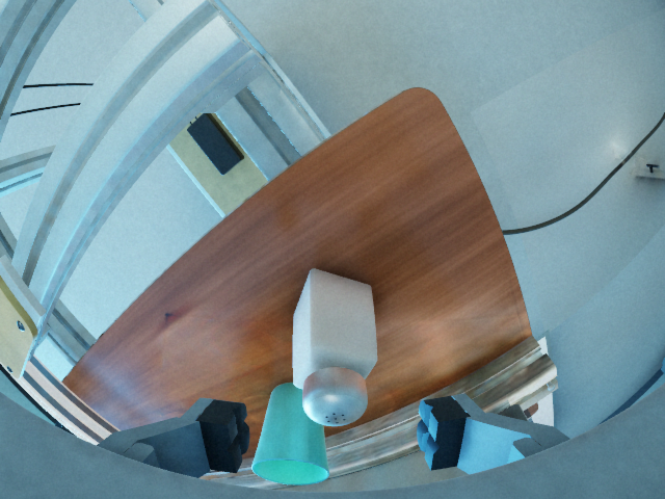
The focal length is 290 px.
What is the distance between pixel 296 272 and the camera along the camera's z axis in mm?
158

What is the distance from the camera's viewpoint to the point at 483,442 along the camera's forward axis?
0.06 meters

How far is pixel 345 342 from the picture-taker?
11.5 cm

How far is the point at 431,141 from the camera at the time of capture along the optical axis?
5.08 inches

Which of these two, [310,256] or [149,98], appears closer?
[149,98]

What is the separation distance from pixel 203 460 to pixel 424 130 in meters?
0.15

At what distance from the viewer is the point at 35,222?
3.91 inches

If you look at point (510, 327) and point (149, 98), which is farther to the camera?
point (510, 327)

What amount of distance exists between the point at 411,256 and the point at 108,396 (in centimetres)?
33.1

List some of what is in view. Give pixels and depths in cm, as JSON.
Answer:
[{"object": "turquoise cup", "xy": [281, 445], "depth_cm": 14.3}]

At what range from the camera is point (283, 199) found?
0.14 metres

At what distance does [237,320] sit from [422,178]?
0.14 meters

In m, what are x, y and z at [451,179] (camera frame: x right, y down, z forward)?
(0.061, -0.036, 0.137)

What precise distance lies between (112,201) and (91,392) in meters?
0.26

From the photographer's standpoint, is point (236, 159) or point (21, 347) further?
point (236, 159)

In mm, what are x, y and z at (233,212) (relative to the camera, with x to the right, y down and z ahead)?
(-51, -19, 142)

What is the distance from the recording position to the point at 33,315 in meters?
0.12

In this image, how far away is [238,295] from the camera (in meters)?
0.16
